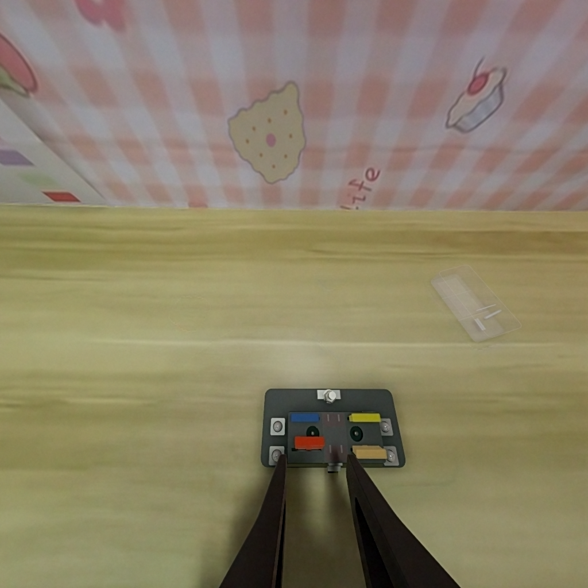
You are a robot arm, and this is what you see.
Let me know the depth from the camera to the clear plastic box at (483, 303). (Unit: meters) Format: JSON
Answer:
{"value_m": 0.201}
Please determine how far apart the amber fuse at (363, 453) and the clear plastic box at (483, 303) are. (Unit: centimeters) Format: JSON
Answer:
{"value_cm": 19.0}
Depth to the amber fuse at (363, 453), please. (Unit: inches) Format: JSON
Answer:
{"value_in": 4.7}
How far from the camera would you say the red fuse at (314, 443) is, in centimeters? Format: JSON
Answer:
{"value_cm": 12.1}
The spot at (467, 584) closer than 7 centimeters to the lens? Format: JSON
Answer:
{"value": false}
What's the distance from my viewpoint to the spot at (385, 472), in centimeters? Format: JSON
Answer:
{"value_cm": 13.8}
